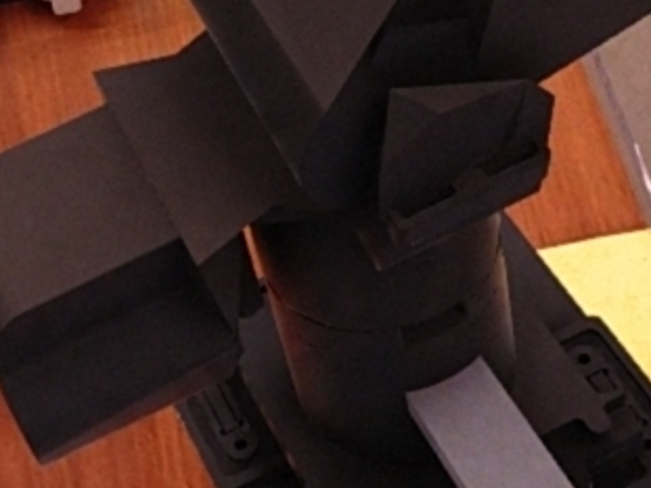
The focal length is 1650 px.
Please verify whether the lens is less than 200 millimetres from pixel column 480, row 348.
[A] Yes
[B] No
Answer: B
What's the z-distance of pixel column 155, row 11 from the camera?
[A] 2822 millimetres
[B] 1727 millimetres
[C] 647 millimetres
[D] 1057 millimetres
Answer: C
Determine the distance from pixel column 480, row 348 to pixel column 361, row 65.
[A] 63 millimetres
[B] 293 millimetres
[C] 631 millimetres
[D] 136 millimetres
Answer: D
Tell me how far it is between pixel column 649, row 480 and pixel column 476, row 174.
[A] 58 millimetres
[B] 183 millimetres
[C] 33 millimetres
[D] 103 millimetres
Answer: D
If I drew a straight line from pixel column 304, row 445 to pixel column 503, row 36, how long would it be?
[A] 268 millimetres
[B] 171 millimetres
Answer: B
Pixel column 649, row 480 — depth?
[A] 646 millimetres
[B] 120 millimetres
[C] 368 millimetres
[D] 210 millimetres
Answer: C
